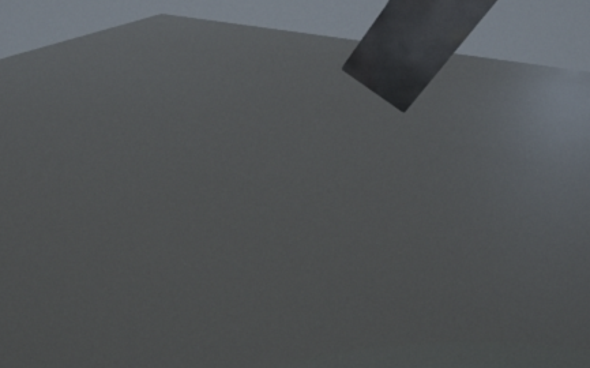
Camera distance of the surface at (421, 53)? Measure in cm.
It's about 22 cm away.
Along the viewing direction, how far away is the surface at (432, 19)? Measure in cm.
Roughly 21 cm.
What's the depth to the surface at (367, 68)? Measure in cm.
Roughly 23 cm.
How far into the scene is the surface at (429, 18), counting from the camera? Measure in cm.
The camera is 21 cm from the surface at (429, 18).
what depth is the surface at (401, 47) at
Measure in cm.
The depth is 22 cm.
